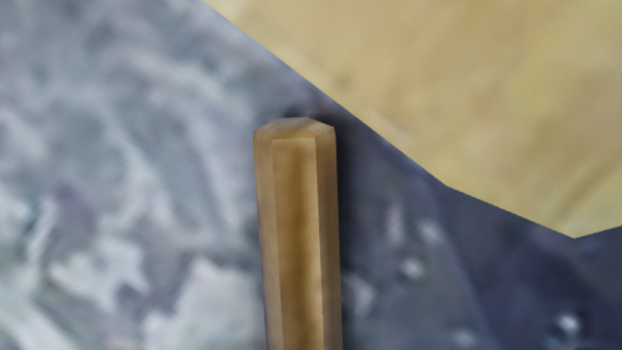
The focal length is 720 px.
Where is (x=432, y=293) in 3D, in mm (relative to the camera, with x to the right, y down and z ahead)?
(18, 18, 110)

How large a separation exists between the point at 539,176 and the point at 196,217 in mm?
50

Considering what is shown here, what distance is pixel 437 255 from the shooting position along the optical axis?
0.108 metres

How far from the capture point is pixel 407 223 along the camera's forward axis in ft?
0.350

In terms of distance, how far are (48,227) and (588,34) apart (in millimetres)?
81

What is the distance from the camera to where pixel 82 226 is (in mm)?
106

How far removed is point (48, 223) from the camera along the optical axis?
0.347 ft

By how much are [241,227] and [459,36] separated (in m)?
0.041

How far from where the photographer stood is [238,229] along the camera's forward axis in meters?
0.107

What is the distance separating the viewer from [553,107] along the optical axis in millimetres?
100

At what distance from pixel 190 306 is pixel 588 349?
0.202 ft

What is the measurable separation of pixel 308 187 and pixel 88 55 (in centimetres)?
3.6

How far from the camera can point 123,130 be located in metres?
0.101

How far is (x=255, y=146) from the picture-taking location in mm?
96

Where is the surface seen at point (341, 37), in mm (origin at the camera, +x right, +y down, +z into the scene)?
(4, -19, 96)

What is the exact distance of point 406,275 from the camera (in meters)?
0.109

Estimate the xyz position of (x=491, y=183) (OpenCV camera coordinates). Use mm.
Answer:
(26, 1, 103)
